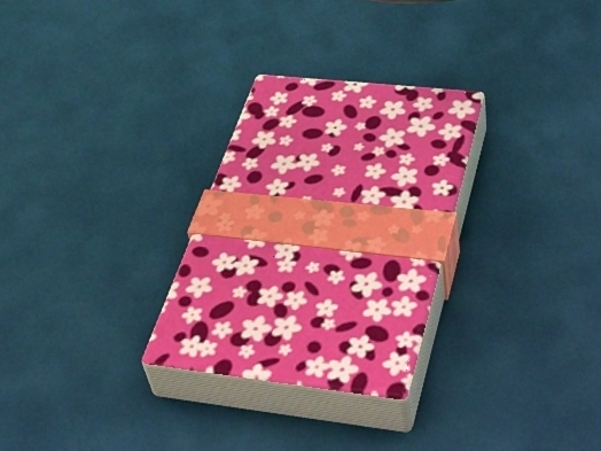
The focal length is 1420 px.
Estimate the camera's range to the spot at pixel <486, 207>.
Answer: 13.5 inches
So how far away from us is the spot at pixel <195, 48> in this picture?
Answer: 15.6 inches
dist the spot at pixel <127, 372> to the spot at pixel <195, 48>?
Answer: 4.3 inches
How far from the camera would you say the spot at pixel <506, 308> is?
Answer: 12.7 inches
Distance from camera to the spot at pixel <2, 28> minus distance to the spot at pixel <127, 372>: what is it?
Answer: 3.4 inches
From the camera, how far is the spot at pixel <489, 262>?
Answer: 13.1 inches
